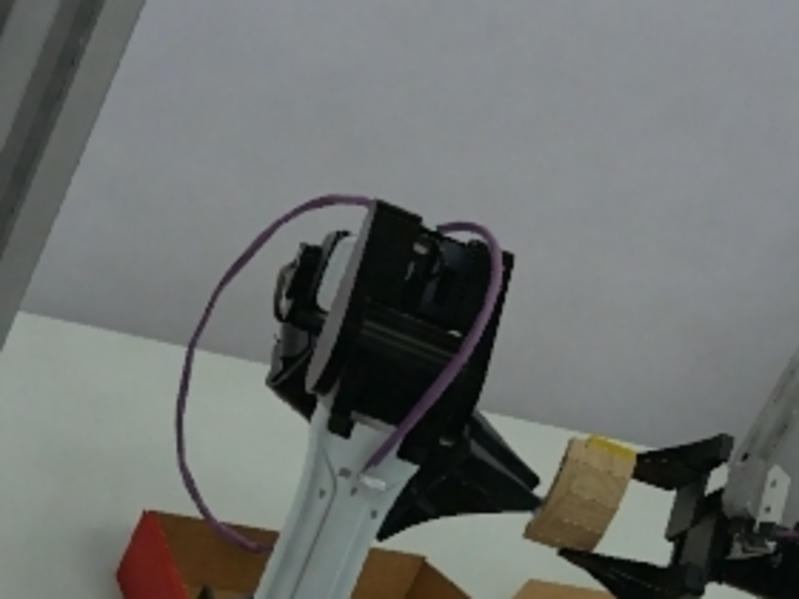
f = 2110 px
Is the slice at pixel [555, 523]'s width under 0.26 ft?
yes
